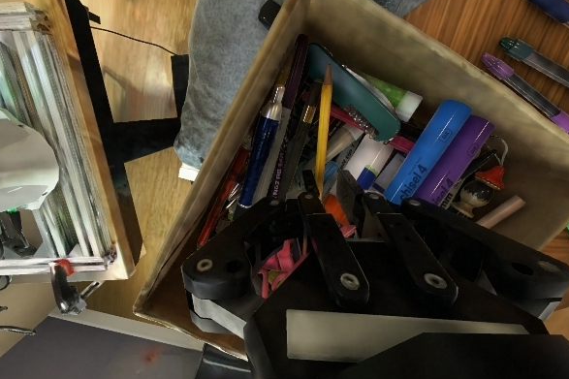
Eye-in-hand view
* **jaw tip to the pen at pixel x=487, y=58 distance:** 0.181 m
* **point x=426, y=116 lateral offset from jaws:** right: 0.092 m
* **Euclidean distance to the yellow pencil at pixel x=325, y=122 from fingertips:** 0.042 m
* **vertical error from the gripper axis to point x=426, y=116, wrist view:** up: 0.039 m
* **point x=426, y=116 along-axis offset from the gripper tips:** 0.047 m
